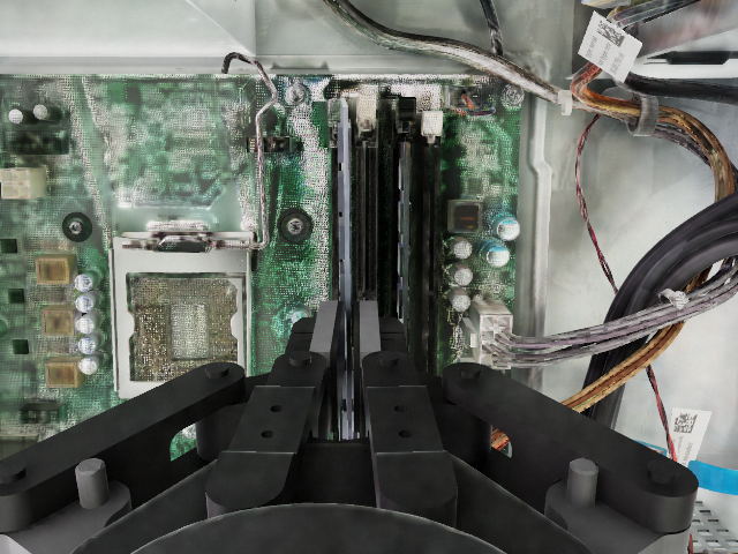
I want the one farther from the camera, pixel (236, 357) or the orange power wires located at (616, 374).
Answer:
Pixel (236, 357).
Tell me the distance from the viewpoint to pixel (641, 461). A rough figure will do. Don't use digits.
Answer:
Thirteen centimetres.
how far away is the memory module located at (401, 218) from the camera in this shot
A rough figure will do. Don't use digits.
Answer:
Twenty-three centimetres.
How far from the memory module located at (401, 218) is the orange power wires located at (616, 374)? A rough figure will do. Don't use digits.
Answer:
Eight centimetres.
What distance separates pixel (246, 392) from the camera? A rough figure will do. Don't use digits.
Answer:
Seventeen centimetres.
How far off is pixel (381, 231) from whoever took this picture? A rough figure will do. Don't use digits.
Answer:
Twenty-six centimetres.
